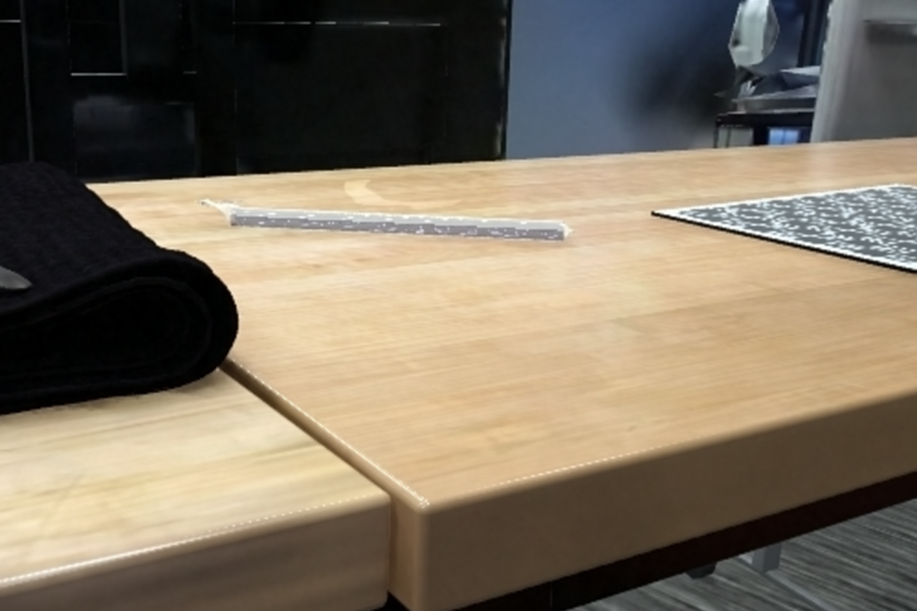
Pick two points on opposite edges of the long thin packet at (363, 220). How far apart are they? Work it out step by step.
Actual size: about 21.8 cm
Opposite edges: (222, 212), (568, 234)
Apparent size = sqrt((568 - 222)^2 + (234 - 212)^2) = 347 px
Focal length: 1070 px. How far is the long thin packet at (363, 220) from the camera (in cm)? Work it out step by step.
Depth = focal length * actual size / apparent size = 1070 * 21.8 / 347 = 67.2 cm
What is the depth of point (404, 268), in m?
0.587
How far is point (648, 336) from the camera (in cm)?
47.4
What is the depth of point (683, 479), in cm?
35.9
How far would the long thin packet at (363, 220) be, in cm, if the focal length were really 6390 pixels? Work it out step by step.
Depth = focal length * actual size / apparent size = 6390 * 21.8 / 347 = 401.4 cm
